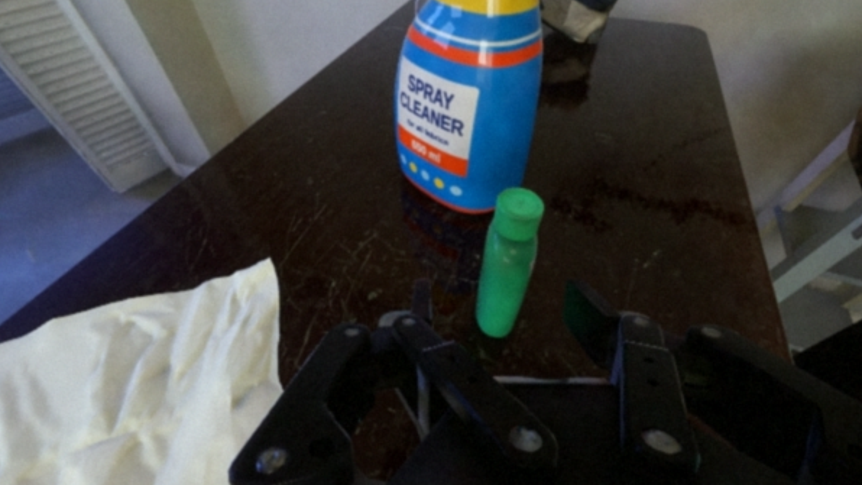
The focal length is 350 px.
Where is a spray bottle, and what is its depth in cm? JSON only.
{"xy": [489, 45], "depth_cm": 19.9}
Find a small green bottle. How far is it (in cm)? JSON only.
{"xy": [509, 258], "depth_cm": 17.1}
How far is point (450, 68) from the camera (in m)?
0.215
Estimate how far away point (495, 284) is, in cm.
18.4
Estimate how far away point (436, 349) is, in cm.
9.7
